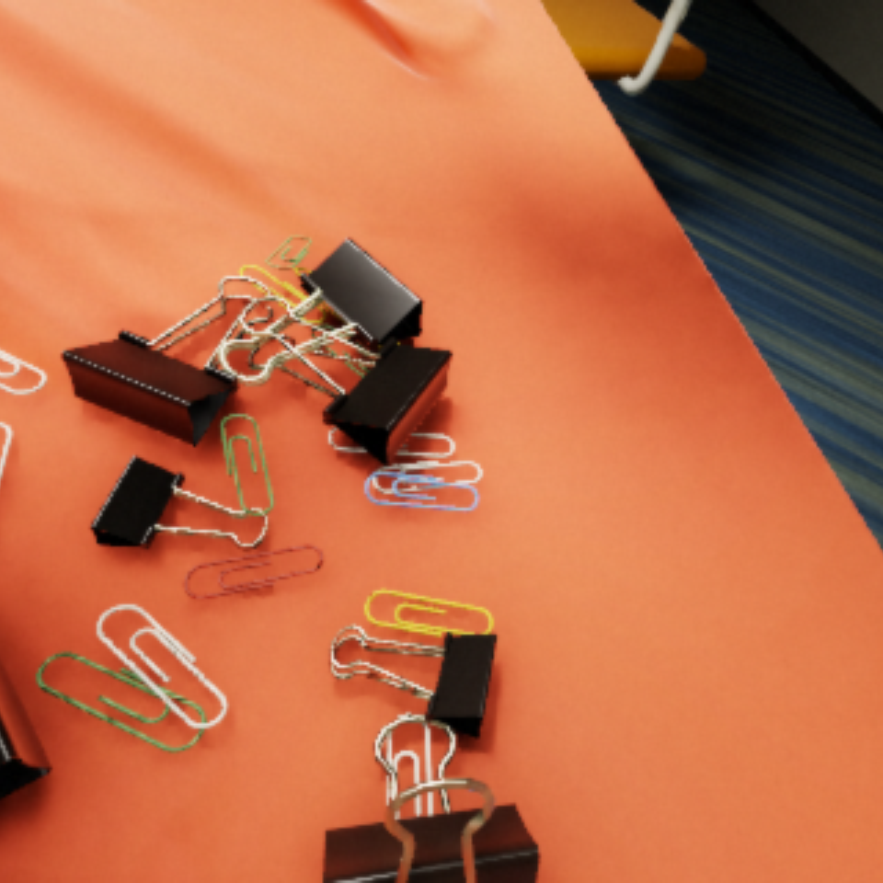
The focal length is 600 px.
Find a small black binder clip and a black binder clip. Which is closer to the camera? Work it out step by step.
Small black binder clip: pixel (136, 522), depth ≈ 12.3 cm
Black binder clip: pixel (409, 373), depth ≈ 15.1 cm
Comparison: 12.3 < 15.1
Answer: small black binder clip
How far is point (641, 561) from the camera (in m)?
0.148
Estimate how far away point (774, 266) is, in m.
1.724
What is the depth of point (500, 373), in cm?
17.8
